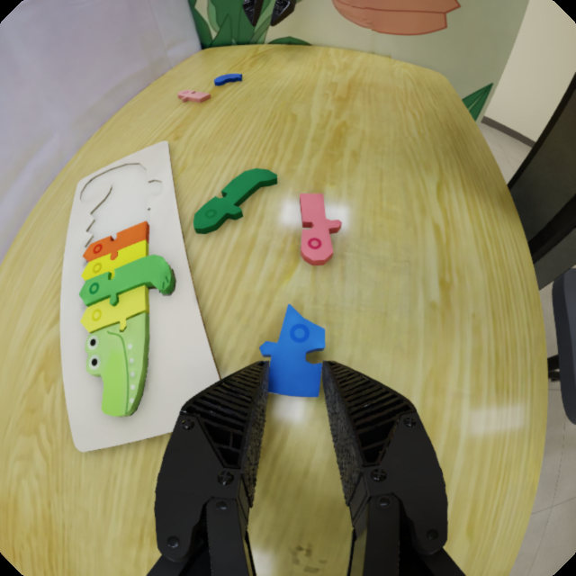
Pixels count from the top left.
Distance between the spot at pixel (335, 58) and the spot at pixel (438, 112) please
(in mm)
259 mm.
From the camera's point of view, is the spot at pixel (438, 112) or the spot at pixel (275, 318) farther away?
The spot at pixel (438, 112).
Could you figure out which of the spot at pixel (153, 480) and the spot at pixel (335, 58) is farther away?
The spot at pixel (335, 58).
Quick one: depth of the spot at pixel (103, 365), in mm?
147 mm.
